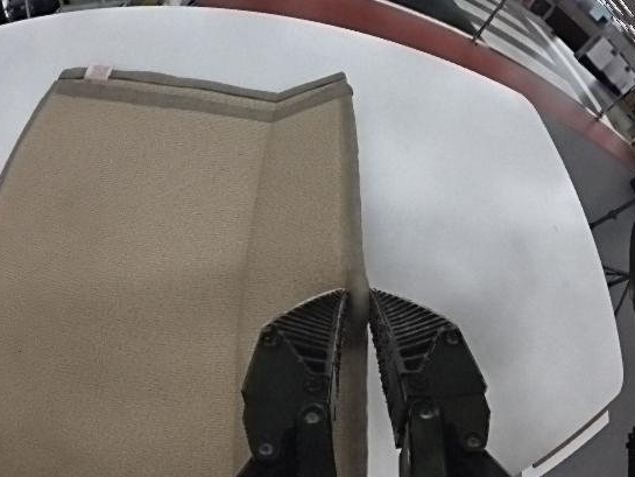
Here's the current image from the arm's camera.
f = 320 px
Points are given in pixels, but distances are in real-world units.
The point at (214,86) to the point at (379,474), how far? About 0.371 m.
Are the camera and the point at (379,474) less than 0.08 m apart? No
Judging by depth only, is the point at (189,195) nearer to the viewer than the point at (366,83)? Yes
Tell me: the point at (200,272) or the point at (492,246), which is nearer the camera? The point at (200,272).
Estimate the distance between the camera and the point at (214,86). About 0.282 m.
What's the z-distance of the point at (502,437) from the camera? I'd say 0.224 m.
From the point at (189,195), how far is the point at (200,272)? Somewhere around 0.063 m.
